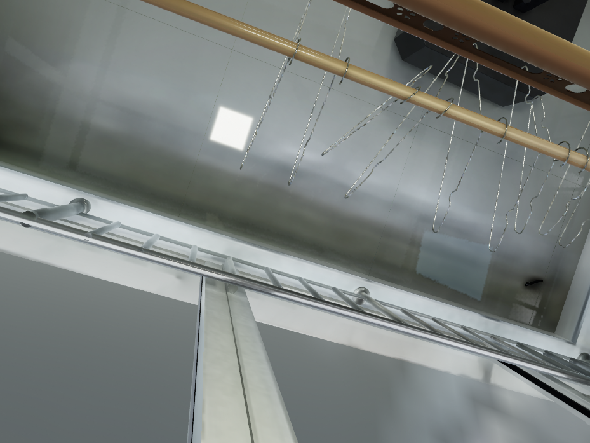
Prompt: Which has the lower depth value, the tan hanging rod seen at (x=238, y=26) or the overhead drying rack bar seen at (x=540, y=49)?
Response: The overhead drying rack bar.

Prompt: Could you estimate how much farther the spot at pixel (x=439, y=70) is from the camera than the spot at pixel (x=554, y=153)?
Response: About 100.7 cm.

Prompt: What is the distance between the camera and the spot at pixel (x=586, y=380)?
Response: About 149.8 cm.

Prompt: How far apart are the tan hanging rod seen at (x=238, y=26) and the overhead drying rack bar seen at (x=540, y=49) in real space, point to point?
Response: About 44.2 cm.

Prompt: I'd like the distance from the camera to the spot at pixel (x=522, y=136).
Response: About 84.6 cm.

